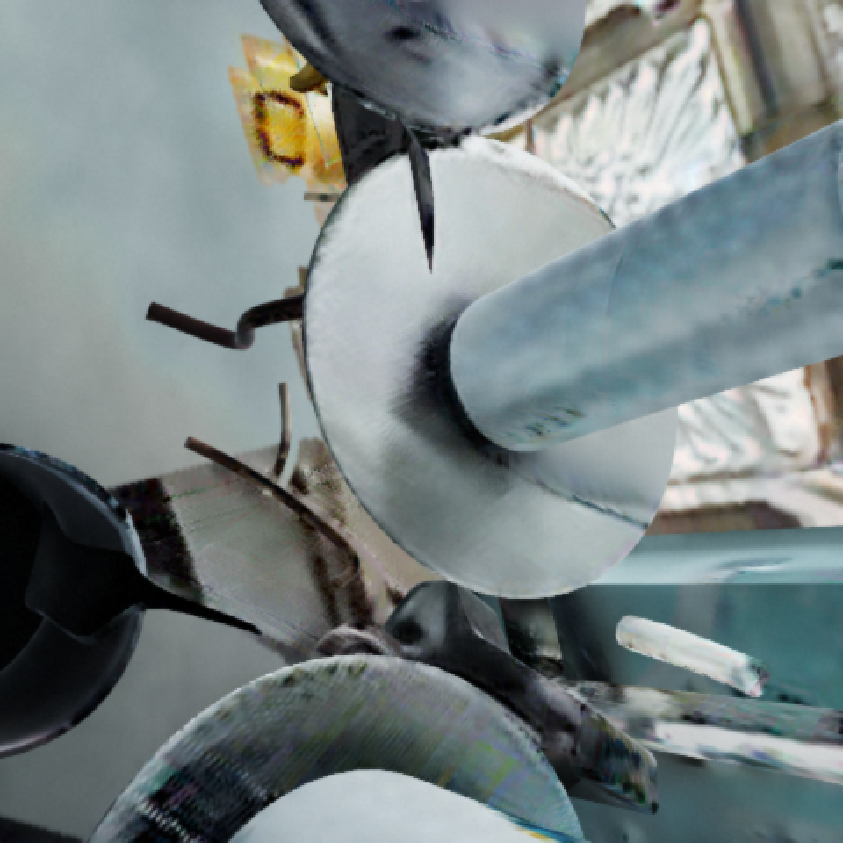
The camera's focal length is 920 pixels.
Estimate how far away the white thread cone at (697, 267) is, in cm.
17.2
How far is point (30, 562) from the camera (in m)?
0.296
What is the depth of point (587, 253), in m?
0.191
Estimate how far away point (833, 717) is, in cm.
18.9
